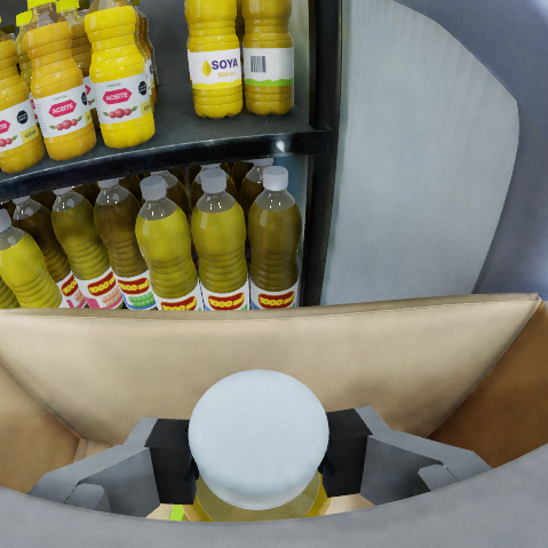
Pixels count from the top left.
Query: What's the distance from my viewpoint to the litre oil bottle at (279, 284)? [cm]
Result: 51.1
Query: How far is the yellow capped oil bottle at (46, 50) from where the picture was taken? [cm]
Result: 22.7
Query: Can you tell how far point (233, 405) is from the camera? [cm]
Result: 7.1
